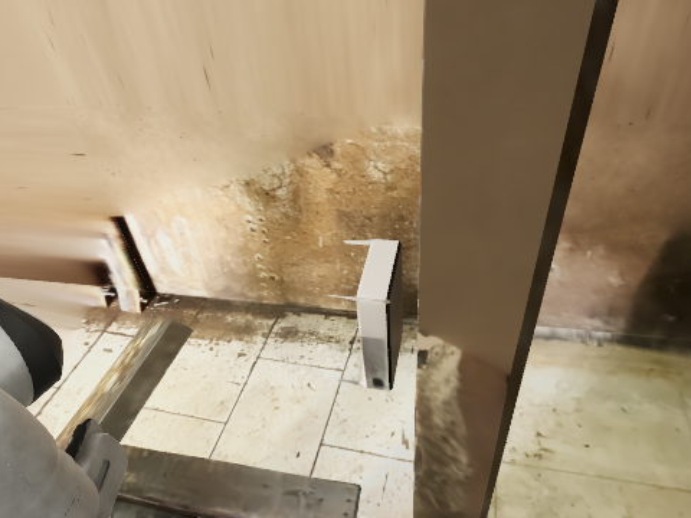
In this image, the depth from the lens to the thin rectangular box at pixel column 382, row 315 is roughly 15 inches.
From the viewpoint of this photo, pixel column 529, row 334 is 26 inches away.
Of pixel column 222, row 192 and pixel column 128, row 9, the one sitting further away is pixel column 222, row 192.
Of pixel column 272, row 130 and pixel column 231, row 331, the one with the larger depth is pixel column 231, row 331.
